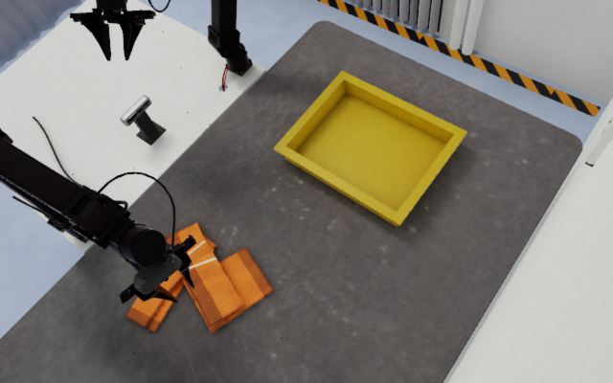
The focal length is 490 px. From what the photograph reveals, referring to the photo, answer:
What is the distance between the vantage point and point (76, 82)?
1444mm

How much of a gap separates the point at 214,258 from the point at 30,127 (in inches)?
28.39

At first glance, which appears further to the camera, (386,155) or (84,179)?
(84,179)

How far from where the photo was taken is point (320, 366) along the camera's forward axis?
3.226 feet

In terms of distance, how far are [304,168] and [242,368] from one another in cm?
45.8

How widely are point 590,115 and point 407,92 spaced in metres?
1.187

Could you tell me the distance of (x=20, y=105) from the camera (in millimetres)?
1429

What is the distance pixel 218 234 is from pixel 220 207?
71 millimetres

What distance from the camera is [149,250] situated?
814 millimetres

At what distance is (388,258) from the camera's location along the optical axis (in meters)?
1.069

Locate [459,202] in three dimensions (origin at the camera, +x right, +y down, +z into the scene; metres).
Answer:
(0.346, 0.025, 1.107)

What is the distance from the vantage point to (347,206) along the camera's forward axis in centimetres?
114.2

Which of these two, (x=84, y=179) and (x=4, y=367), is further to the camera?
(x=84, y=179)

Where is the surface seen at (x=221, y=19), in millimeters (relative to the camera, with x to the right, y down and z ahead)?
(-208, -422, 1202)

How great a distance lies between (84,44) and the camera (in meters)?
1.513

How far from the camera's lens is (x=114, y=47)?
1.491 metres

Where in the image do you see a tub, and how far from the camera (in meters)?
(381, 148), 1.196 meters

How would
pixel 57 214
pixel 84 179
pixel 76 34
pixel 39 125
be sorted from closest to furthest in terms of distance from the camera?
1. pixel 57 214
2. pixel 84 179
3. pixel 39 125
4. pixel 76 34
